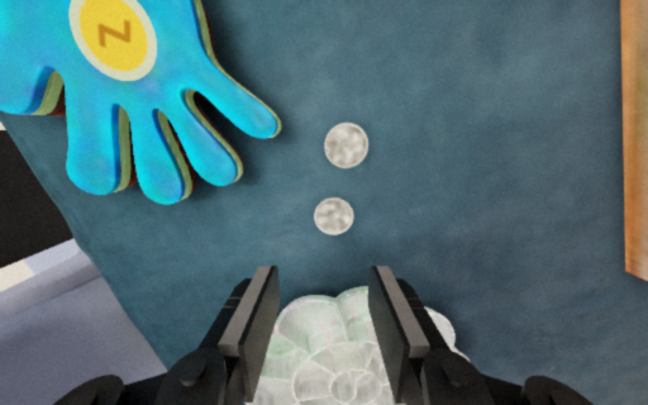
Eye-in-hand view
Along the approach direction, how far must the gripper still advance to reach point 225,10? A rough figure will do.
About 5 centimetres.
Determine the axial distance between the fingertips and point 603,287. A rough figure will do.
About 5 centimetres, forward only.
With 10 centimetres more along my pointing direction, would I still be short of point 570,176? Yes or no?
no
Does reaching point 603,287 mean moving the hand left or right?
My answer: right.
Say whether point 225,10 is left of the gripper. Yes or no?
yes
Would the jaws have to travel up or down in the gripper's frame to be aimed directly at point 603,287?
Go down.
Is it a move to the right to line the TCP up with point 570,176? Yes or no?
yes
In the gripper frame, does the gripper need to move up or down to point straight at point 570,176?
It's up in the gripper's frame.
